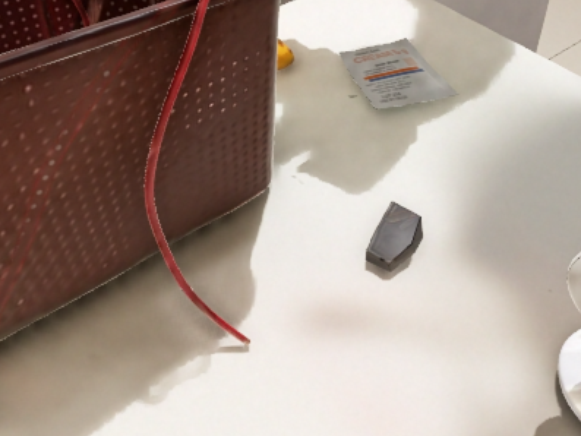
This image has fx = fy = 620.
**Who's farther from the camera here, point <161, 284> or the red wire @ <158, 135>?**
point <161, 284>

**Give me the direct distance from point <548, 53> to point <390, 92>. I need it in cm. No need to be exact. Leave out the unit.**
152

**How far is the small black block @ <398, 227> from me, looking through this camera? I need it in cm. No need to be exact. Leave out the unit.**
33

**Is point <19, 31> more distant from the camera than 70 cm? Write 1 for yes and 0 for no.**
0

**Is point <136, 125> further away from the camera than point <548, 53>? Write 1 for yes and 0 for no.**
0

**How far apart, point to point, are point <136, 125> and point <537, 351>? I need it in cm. No need to be exact. Leave out the unit.**
21

